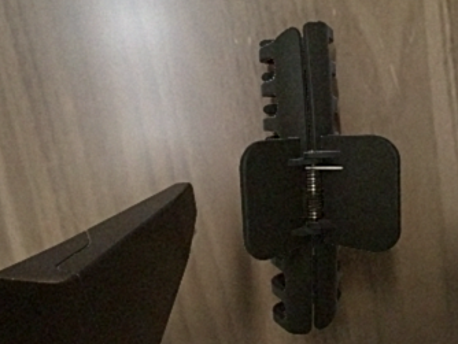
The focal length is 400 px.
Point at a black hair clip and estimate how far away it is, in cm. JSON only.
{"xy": [344, 203], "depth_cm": 12.1}
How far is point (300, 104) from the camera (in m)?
0.125
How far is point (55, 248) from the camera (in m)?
0.072
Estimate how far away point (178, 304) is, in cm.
16.7
